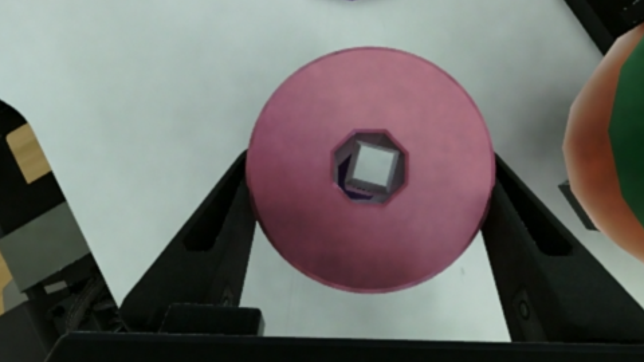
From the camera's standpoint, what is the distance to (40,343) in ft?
1.041

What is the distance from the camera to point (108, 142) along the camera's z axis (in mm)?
218

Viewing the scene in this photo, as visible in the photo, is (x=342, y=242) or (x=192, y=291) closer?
(x=192, y=291)

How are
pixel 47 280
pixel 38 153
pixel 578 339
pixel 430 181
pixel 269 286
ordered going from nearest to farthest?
pixel 578 339 < pixel 430 181 < pixel 269 286 < pixel 47 280 < pixel 38 153

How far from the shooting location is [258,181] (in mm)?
102

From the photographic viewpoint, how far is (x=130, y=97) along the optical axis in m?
0.219

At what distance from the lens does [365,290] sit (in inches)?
3.90

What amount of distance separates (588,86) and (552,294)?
98 millimetres

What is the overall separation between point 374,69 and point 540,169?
152mm

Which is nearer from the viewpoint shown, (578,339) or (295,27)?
(578,339)

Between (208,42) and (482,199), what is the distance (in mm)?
194

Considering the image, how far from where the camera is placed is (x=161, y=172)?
21.5 centimetres

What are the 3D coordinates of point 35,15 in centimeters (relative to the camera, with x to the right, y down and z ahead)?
(-18.9, -11.0, 22.6)

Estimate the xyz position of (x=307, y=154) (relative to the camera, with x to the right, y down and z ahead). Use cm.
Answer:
(-0.4, -0.8, 10.1)

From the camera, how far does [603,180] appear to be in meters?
0.114

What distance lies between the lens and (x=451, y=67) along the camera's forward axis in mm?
203

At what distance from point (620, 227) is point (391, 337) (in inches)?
5.13
